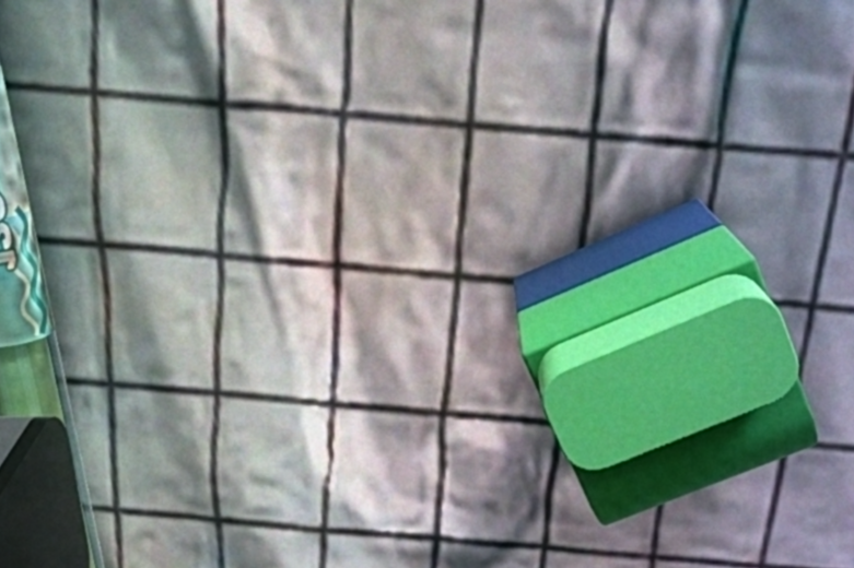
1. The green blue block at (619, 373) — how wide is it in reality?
5.9 centimeters, roughly.
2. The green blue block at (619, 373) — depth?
Its depth is about 26.8 centimeters.
